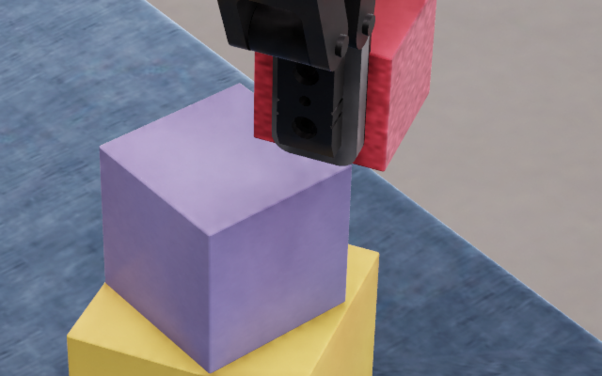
camera-nearest of the point at [123, 179] and the point at [283, 63]: point at [283, 63]
the point at [356, 276] z distance from camera (inches): 24
estimated depth of the purple cube at pixel [249, 208] (inches): 22
the point at [289, 359] depth estimate (inches): 23
distance camera to the point at [102, 155] (inches): 23
the point at [182, 196] depth (inches): 22
estimated depth of the point at [178, 281] (inches): 22
